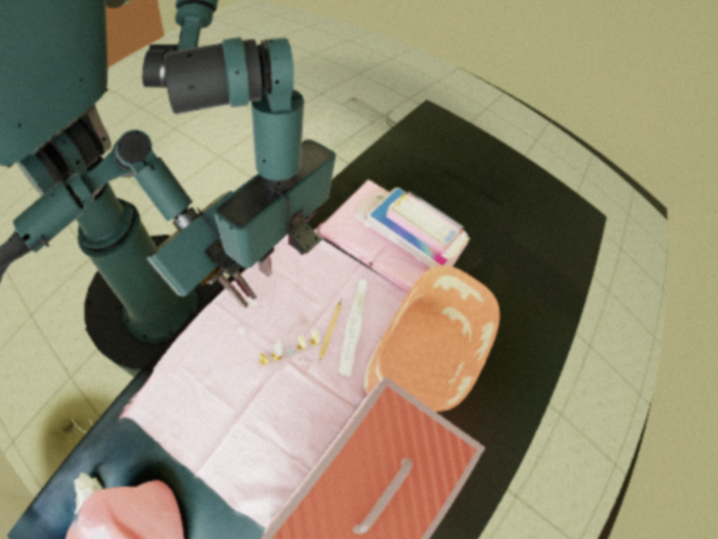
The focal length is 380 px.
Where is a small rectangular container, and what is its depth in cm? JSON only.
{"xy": [435, 226], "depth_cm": 63.3}
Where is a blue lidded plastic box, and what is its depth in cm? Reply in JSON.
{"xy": [395, 234], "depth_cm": 63.7}
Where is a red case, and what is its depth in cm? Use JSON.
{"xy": [347, 516], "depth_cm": 36.6}
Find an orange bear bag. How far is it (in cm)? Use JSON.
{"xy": [415, 345], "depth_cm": 61.5}
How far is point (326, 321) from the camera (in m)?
0.630
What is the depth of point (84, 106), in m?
0.455
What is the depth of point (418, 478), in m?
0.386
